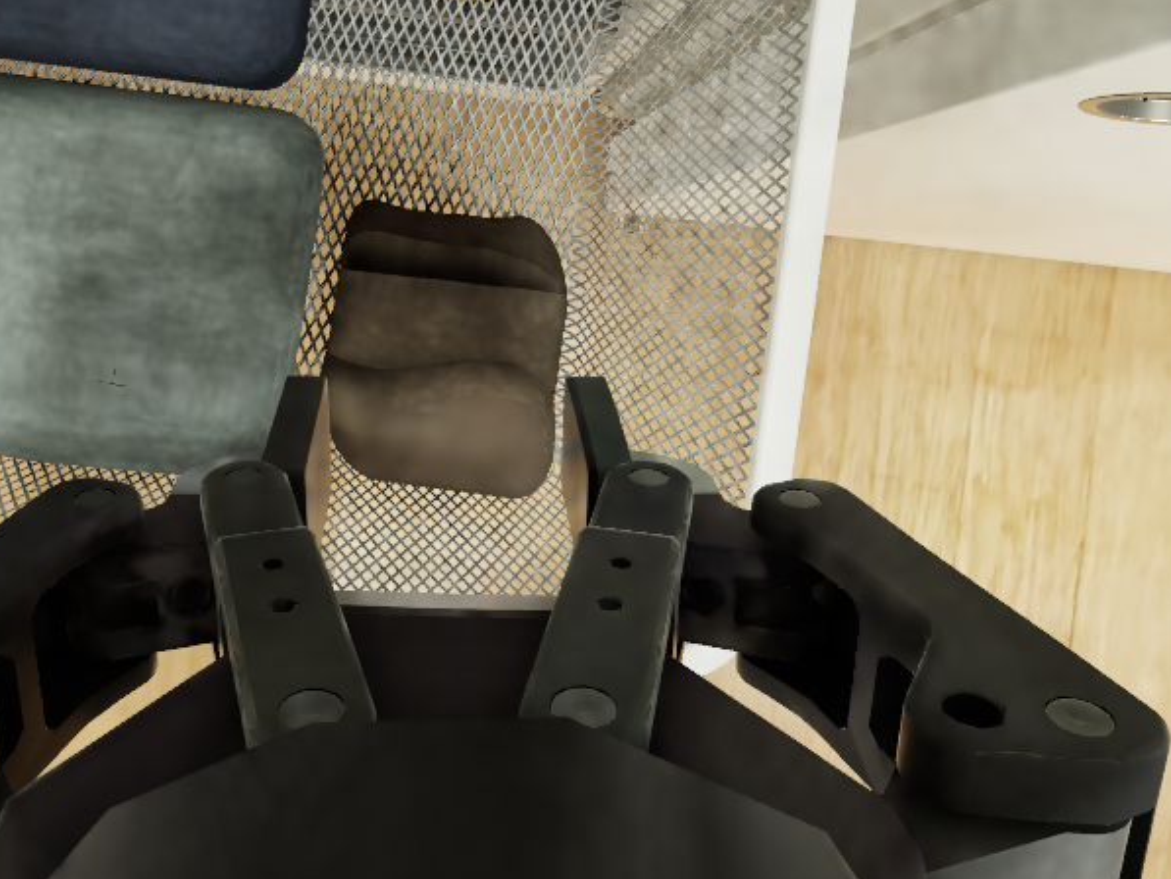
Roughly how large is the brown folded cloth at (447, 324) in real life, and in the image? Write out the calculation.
Actual size: about 10.7 cm
Edges: (428, 488), (460, 214)
Apparent size = sqrt((460 - 428)^2 + (488 - 214)^2) = 276 px
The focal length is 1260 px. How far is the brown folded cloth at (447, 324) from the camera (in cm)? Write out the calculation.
Depth = focal length * actual size / apparent size = 1260 * 10.7 / 276 = 48.8 cm
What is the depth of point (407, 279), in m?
0.465
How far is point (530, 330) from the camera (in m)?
0.473
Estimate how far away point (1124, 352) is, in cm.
135.7
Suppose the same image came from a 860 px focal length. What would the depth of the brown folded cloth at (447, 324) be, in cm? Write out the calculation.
Depth = focal length * actual size / apparent size = 860 * 10.7 / 276 = 33.3 cm
